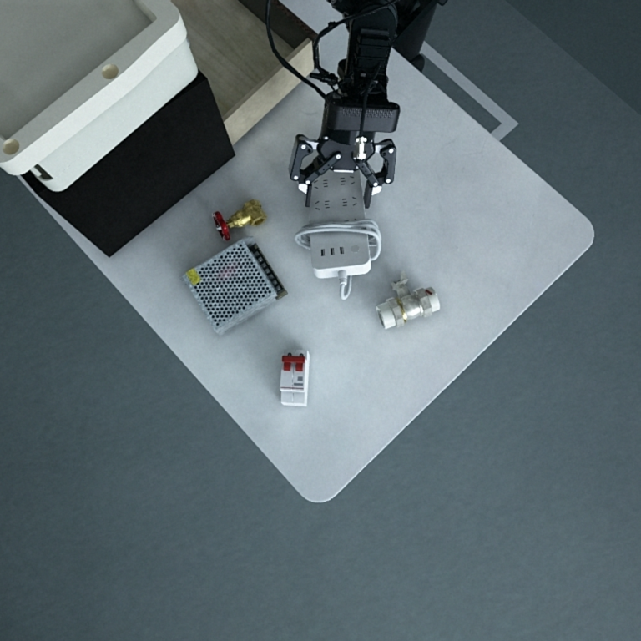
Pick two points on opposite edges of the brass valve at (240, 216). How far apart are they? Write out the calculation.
Physical span ≈ 7.7 cm
Opposite edges: (217, 228), (261, 206)
Apparent span = √((261 - 217)² + (228 - 206)²) = 49 px
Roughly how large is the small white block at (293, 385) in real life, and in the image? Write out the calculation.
Physical span ≈ 7.9 cm
Opposite edges: (292, 405), (296, 349)
Apparent span = √((296 - 292)² + (405 - 349)²) = 56 px
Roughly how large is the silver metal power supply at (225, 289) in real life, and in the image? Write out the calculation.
Physical span ≈ 12.3 cm
Opposite edges: (200, 305), (268, 263)
Apparent span = √((268 - 200)² + (305 - 263)²) = 80 px
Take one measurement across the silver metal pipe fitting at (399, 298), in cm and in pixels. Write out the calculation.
Physical span ≈ 8.8 cm
Opposite edges: (376, 307), (432, 287)
Apparent span = √((432 - 376)² + (307 - 287)²) = 59 px
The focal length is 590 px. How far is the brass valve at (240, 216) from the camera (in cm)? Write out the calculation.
Depth = focal length × physical span / apparent span = 590 × 7.7 / 49 = 92.7 cm
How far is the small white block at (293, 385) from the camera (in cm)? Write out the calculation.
Depth = focal length × physical span / apparent span = 590 × 7.9 / 56 = 83.2 cm
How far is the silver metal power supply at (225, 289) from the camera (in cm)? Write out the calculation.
Depth = focal length × physical span / apparent span = 590 × 12.3 / 80 = 90.7 cm
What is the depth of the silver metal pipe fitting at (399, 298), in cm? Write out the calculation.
Depth = focal length × physical span / apparent span = 590 × 8.8 / 59 = 88.0 cm
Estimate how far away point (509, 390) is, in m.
1.60
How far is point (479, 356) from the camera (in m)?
1.62
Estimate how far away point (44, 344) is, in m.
1.68
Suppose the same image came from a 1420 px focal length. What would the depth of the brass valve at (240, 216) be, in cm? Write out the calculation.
Depth = focal length × physical span / apparent span = 1420 × 7.7 / 49 = 223.1 cm
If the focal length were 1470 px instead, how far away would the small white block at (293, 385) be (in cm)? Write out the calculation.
Depth = focal length × physical span / apparent span = 1470 × 7.9 / 56 = 207.4 cm
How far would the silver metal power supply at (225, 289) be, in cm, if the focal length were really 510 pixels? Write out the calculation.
Depth = focal length × physical span / apparent span = 510 × 12.3 / 80 = 78.4 cm
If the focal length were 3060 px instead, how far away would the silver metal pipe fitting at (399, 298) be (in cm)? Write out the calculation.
Depth = focal length × physical span / apparent span = 3060 × 8.8 / 59 = 456.4 cm
